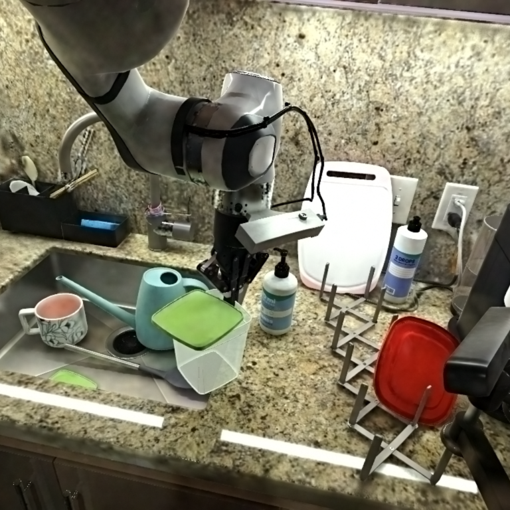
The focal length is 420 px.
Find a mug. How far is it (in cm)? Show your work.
Location: (54, 328)
Edges: (23, 330), (84, 314)
Apparent span = sqrt((84 - 23)^2 + (330 - 314)^2) = 63 px
Actual span: about 13.9 cm
Distance from the camera = focal length * actual span / apparent span = 420 * 13.9 / 63 = 92.7 cm
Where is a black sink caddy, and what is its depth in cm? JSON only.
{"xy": [38, 221], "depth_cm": 106.6}
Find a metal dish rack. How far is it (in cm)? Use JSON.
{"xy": [354, 417], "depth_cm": 65.1}
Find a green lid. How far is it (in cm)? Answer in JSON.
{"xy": [187, 325], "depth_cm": 60.9}
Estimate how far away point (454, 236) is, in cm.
91.1
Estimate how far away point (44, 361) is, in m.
0.934
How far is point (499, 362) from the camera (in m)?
0.363
